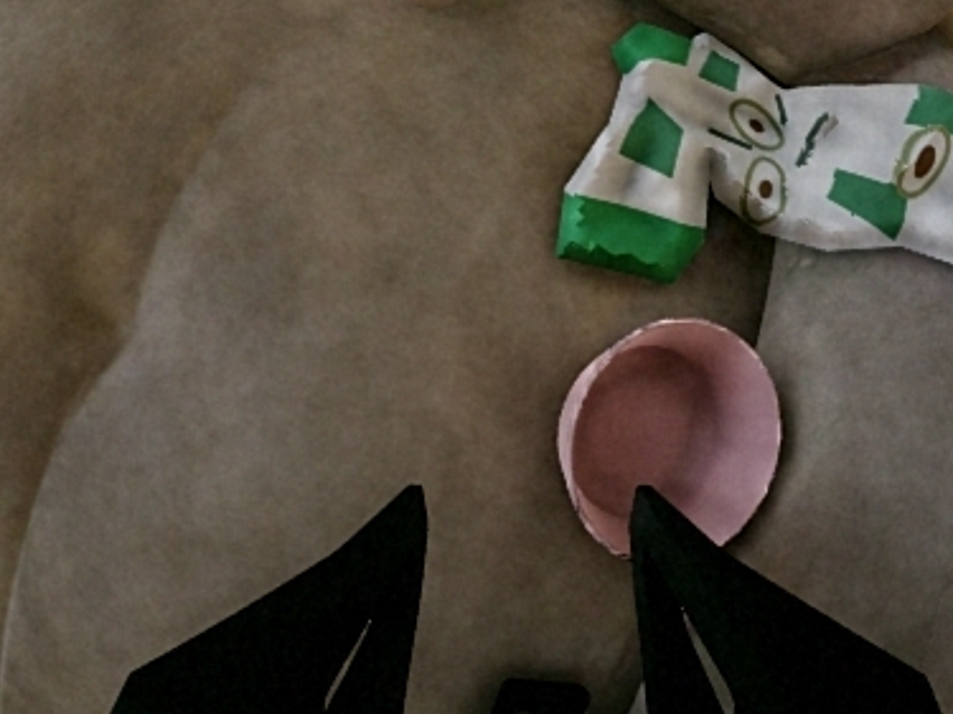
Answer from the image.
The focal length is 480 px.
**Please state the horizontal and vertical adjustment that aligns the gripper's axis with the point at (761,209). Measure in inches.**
Shift 4.7 inches right and 1.9 inches up.

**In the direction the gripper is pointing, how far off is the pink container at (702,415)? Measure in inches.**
Around 3.1 inches to go.

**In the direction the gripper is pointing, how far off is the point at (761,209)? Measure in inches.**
Around 5.7 inches to go.

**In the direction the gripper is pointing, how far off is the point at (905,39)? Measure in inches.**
Around 7.2 inches to go.

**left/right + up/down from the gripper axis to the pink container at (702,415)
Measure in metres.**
Go 0.074 metres right and 0.028 metres down.

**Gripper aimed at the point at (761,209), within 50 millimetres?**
no

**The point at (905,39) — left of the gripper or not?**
no

